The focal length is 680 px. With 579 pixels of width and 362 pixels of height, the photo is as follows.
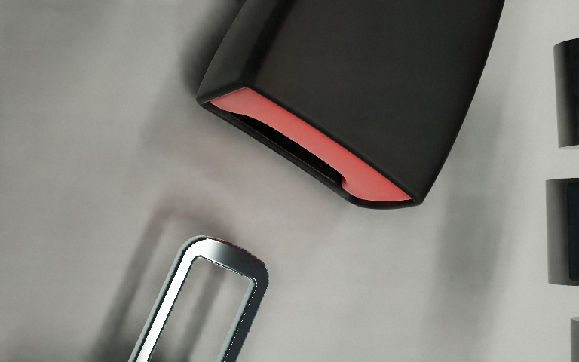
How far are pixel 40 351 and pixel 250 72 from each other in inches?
2.88

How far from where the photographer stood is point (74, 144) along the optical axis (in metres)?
0.14

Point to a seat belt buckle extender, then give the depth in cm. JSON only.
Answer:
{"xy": [237, 335], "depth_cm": 14.5}

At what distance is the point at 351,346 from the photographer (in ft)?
0.57

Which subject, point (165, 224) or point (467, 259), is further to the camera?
point (467, 259)

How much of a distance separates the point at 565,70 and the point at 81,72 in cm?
10.8

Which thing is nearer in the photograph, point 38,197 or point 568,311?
point 38,197

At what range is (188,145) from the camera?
0.509 ft

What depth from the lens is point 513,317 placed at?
0.643 feet

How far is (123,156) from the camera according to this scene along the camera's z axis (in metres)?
0.15

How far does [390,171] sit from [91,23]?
71mm

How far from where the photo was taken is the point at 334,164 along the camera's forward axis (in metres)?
0.15

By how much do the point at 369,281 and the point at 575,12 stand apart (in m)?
0.10

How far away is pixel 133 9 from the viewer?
15.0 cm

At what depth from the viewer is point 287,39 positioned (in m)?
0.13

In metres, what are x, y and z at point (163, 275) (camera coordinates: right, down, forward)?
(-0.028, 0.021, 0.153)

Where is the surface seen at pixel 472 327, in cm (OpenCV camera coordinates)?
(5.1, 4.1, 19.0)

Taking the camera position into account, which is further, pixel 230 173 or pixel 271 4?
pixel 230 173
